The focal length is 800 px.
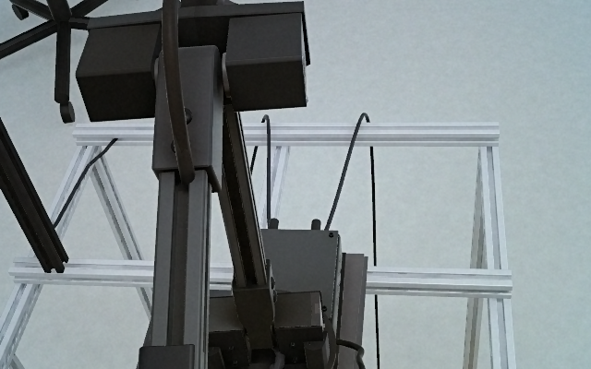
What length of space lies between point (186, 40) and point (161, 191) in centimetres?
9.0

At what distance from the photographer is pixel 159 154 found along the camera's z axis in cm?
33.7

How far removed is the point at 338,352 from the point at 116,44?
0.39 metres

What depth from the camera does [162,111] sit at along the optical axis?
1.137 ft

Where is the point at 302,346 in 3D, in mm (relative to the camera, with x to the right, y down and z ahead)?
(5, 116, 571)

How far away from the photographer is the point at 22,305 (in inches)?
31.84

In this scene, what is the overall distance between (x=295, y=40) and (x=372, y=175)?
2.262ft

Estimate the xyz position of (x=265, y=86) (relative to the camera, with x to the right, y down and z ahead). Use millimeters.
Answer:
(-13, -44, 359)

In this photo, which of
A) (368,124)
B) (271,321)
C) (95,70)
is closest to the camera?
(95,70)

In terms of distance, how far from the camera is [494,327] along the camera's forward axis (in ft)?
2.40

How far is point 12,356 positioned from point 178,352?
550mm

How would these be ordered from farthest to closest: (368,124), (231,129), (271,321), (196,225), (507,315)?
(368,124) > (507,315) > (271,321) > (231,129) > (196,225)

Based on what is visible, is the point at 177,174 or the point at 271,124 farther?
the point at 271,124

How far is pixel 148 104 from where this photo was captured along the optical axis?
36.5cm

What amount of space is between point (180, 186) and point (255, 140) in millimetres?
601

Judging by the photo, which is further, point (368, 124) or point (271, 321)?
point (368, 124)

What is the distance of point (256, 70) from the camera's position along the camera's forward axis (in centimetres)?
35.3

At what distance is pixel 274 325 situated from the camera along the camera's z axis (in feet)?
1.83

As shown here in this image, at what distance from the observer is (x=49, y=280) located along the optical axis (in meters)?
0.82

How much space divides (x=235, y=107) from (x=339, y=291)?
37.6 cm

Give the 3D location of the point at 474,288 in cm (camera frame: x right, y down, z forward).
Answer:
(16.6, 9.7, 74.5)

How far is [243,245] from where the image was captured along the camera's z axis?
1.673 ft

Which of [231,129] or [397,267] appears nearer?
[231,129]
